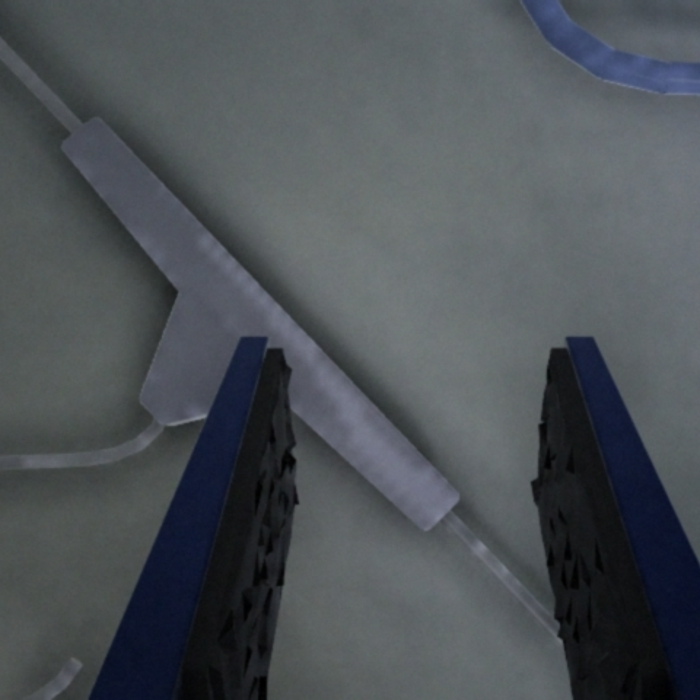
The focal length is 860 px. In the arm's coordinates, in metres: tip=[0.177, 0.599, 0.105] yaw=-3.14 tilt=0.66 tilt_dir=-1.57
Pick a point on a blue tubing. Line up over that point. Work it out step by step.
Blue tubing: at (643, 69)
Spot straight below the gripper: (412, 432)
Gap right in the image ≈ 0.039 m
Gap up in the image ≈ 0.060 m
Image right, in the arm's axes = (cos(yaw), sin(yaw)) = (cos(-3.14), sin(-3.14)) = (-1.000, -0.002)
Image up, in the arm's axes = (-sin(yaw), cos(yaw)) = (0.002, -1.000)
Move = gap right · image right + gap up · image up = 0.039 · (-1.000, -0.002) + 0.060 · (0.002, -1.000) = (-0.039, -0.060) m
Target = tip + move = (0.177, 0.599) + (-0.039, -0.060) = (0.138, 0.539) m
Distance to move = √((-0.039)² + (-0.060)²) = 0.072 m
Lined up to begin with (within 0.02 m)? 0.072 ≥ 0.02, so no
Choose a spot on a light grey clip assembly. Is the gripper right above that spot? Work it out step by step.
Light grey clip assembly: at (180, 245)
Spot straight below the gripper: (412, 432)
Gap right in the image ≈ -0.042 m
Gap up in the image ≈ 0.033 m
Image right, in the arm's axes = (cos(yaw), sin(yaw)) = (cos(-3.14), sin(-3.14)) = (-1.000, -0.002)
Image up, in the arm's axes = (-sin(yaw), cos(yaw)) = (0.002, -1.000)
Move = gap right · image right + gap up · image up = -0.042 · (-1.000, -0.002) + 0.033 · (0.002, -1.000) = (0.042, -0.033) m
Target = tip + move = (0.177, 0.599) + (0.042, -0.033) = (0.219, 0.566) m
Distance to move = √(0.042² + (-0.033)²) = 0.053 m
Lined up (within 0.02 m)? 0.053 ≥ 0.02, so no
